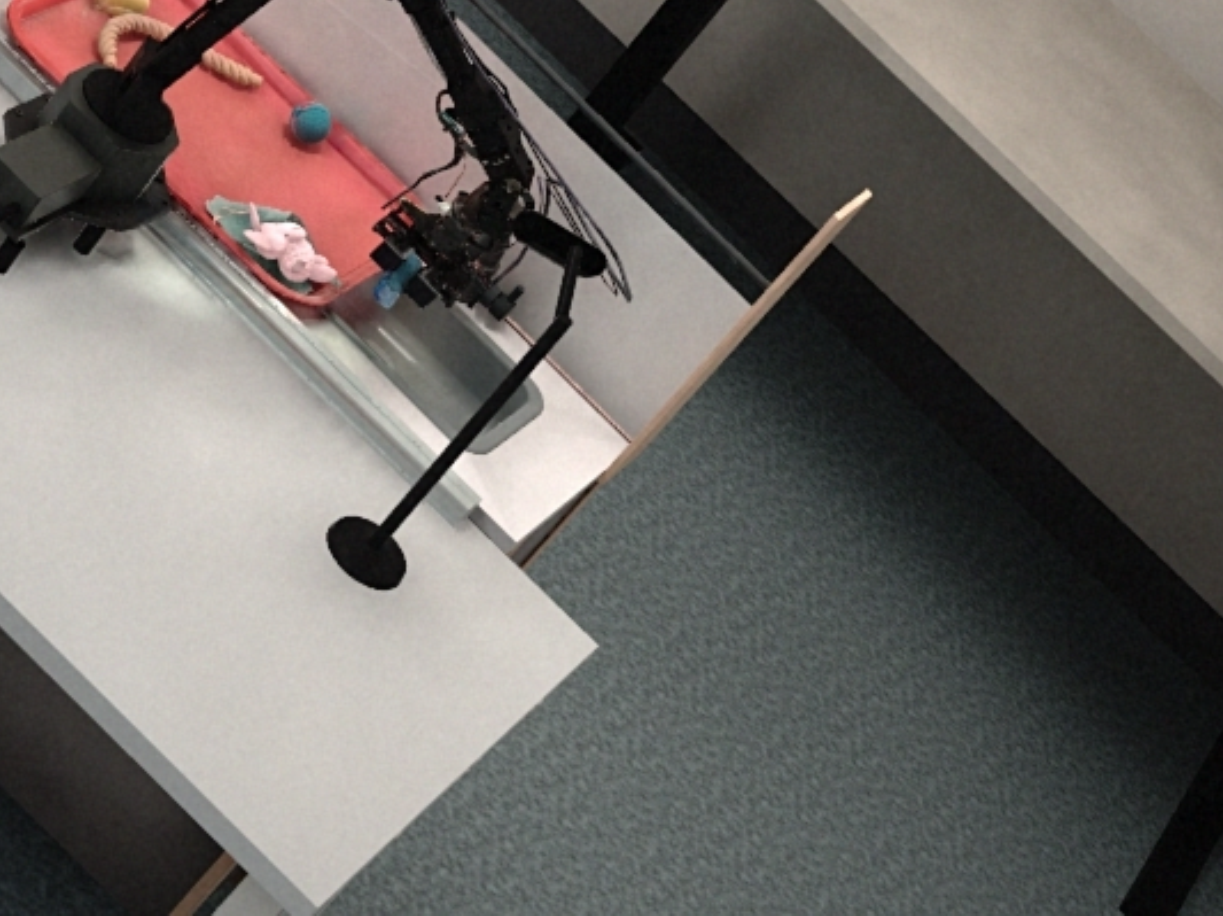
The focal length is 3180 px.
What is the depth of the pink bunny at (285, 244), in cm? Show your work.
True span ≈ 9.7 cm
Edges: (250, 212), (326, 282)
Apparent span = √((326 - 250)² + (282 - 212)²) = 103 px
Distance = focal length × true span / apparent span = 3180 × 9.7 / 103 = 299.5 cm
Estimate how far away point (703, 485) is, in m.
4.680
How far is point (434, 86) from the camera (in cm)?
314.2
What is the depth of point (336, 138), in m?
3.184
